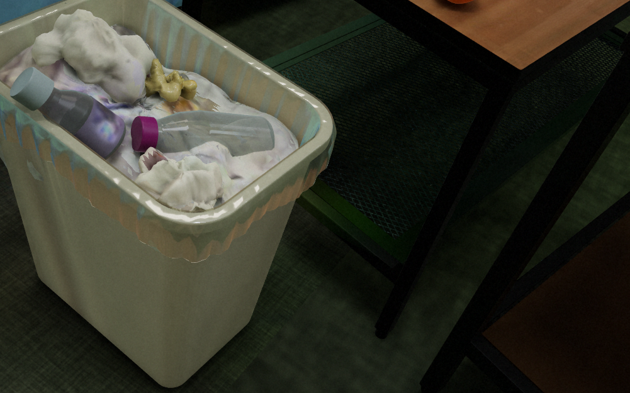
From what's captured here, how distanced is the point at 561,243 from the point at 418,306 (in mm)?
314

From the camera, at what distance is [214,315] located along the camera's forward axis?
791 mm

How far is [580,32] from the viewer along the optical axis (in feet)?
2.432

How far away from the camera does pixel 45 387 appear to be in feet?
2.759

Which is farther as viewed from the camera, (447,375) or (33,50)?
(447,375)

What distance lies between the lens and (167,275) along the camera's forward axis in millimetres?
669

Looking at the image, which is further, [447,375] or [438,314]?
[438,314]

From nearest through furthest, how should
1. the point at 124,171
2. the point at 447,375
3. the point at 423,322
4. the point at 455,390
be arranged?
the point at 124,171
the point at 447,375
the point at 455,390
the point at 423,322

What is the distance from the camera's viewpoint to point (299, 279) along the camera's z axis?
1.025 m

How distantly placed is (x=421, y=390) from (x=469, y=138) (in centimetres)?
36.8

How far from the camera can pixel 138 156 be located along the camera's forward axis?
68.9 centimetres

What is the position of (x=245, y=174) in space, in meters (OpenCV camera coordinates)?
(-0.070, -0.022, 0.707)

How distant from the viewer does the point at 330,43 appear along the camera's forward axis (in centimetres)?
123.1

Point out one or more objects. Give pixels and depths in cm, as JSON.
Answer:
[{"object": "crumpled tissue", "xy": [80, 29], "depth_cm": 68.5}, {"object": "translucent bottle", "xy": [250, 137], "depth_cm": 71.9}]

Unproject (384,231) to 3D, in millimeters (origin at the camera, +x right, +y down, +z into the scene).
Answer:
(93, 47, 948)

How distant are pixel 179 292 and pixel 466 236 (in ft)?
1.973

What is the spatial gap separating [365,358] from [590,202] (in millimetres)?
572

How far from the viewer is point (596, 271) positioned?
3.079ft
